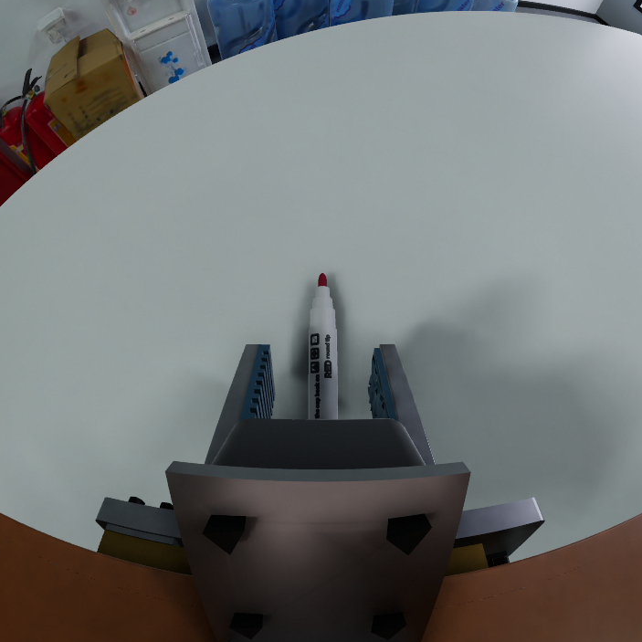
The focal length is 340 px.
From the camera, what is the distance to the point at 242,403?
9.4 cm

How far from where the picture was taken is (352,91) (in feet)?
0.642

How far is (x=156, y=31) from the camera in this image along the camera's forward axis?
2.510ft

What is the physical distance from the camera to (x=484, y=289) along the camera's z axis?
0.160 meters

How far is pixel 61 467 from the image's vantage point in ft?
0.449

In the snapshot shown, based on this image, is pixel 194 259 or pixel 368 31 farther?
pixel 368 31

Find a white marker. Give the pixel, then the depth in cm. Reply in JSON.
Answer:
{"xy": [325, 342], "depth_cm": 14.2}

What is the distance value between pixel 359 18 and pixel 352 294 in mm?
1495

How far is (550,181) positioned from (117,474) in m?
0.314

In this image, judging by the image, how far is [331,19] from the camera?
3.487ft

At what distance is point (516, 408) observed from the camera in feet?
0.476

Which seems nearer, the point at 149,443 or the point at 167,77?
the point at 149,443

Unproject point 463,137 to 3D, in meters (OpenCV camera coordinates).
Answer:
(0.093, -0.121, 0.186)

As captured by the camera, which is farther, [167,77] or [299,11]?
[299,11]

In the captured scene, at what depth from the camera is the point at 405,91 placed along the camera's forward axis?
0.197 m

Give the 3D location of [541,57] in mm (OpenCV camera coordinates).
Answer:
(231, -281, 226)

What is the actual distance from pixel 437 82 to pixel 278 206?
165mm

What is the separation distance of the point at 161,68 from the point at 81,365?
1319 millimetres
